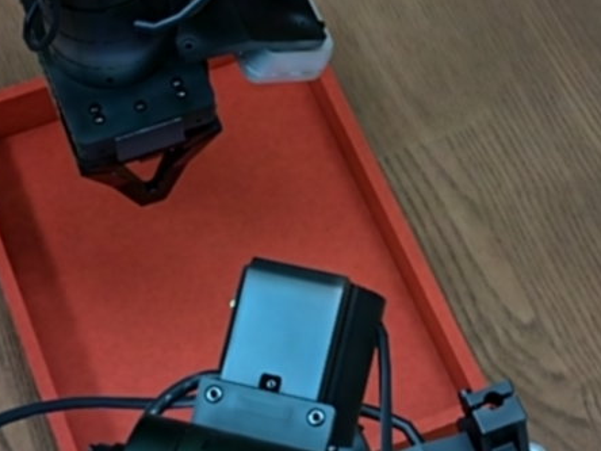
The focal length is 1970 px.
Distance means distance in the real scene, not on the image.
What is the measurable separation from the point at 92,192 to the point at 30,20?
292mm

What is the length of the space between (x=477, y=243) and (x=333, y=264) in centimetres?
8.3

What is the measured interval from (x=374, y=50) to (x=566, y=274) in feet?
0.627

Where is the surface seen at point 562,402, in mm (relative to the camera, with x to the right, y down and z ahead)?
(141, 95, 1056)

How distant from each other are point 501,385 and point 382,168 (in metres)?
0.373

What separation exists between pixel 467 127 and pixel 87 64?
1.169 feet

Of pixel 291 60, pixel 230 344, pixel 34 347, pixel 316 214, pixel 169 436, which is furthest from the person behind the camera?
pixel 316 214

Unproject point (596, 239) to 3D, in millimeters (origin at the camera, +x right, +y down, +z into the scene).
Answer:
(167, 8, 1111)

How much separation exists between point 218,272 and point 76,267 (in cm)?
8.1

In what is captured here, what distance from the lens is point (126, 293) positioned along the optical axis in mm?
1099

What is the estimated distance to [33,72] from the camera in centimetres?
119.1

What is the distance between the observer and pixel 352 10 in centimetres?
120.7

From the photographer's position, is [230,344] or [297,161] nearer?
[230,344]

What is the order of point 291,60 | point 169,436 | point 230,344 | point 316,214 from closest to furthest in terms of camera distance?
point 169,436, point 230,344, point 291,60, point 316,214

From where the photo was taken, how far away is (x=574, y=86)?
116.9cm

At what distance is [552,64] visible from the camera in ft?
3.867

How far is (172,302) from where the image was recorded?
1095 millimetres

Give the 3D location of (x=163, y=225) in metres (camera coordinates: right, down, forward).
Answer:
(-0.078, 0.000, 1.123)

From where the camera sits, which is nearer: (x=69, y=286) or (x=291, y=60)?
(x=291, y=60)

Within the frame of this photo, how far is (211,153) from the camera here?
114.8cm

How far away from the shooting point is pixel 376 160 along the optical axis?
3.761 ft

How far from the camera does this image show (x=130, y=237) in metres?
1.119

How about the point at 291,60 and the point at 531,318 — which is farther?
the point at 531,318
